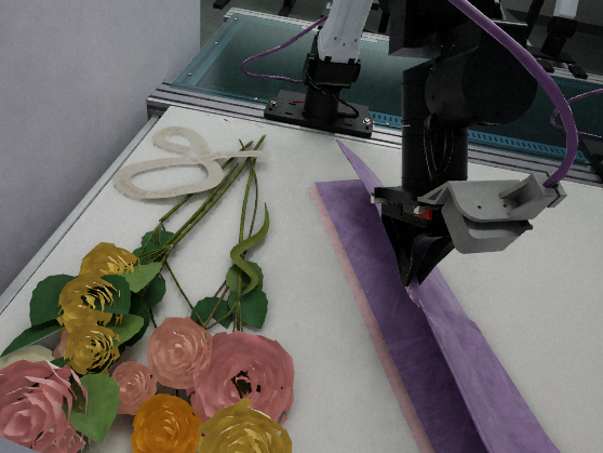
Relative to the camera, the cream ribbon at pixel (204, 155) sits at a depth of 73.2 cm.
Seen from the camera, the flower spray at pixel (267, 388) lies at a depth of 42.6 cm.
Of the spot at (277, 117) and the spot at (401, 263), the one sitting further away is the spot at (277, 117).
